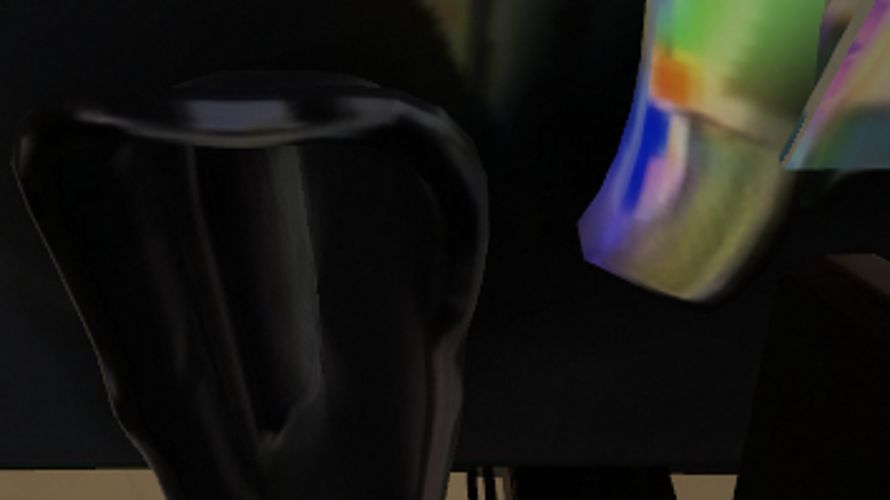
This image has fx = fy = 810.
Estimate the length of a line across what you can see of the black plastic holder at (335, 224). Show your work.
Actual span ≈ 5.2 cm
Edges: (81, 319), (469, 319)
Span in the image = 469 − 81 = 388 px
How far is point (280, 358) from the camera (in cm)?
15.6
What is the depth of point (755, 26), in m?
0.08
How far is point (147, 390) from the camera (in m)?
0.12
